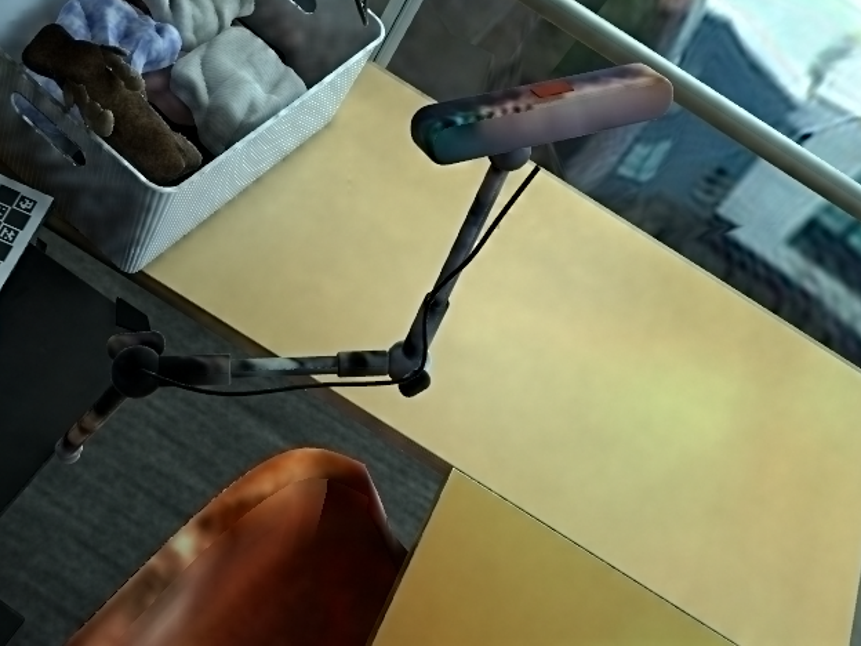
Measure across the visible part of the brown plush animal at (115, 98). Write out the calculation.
Real size ≈ 19.0 cm
Edges: (45, 25), (187, 172)
Apparent size = sqrt((187 - 45)^2 + (172 - 25)^2) = 204 px
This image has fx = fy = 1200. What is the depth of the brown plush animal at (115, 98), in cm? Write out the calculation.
Depth = focal length * real size / apparent size = 1200 * 19.0 / 204 = 111.8 cm
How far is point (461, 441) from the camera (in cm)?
127.4
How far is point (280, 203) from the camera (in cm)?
136.7
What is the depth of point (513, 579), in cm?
120.4
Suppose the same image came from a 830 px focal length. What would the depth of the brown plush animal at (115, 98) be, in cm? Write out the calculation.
Depth = focal length * real size / apparent size = 830 * 19.0 / 204 = 77.3 cm
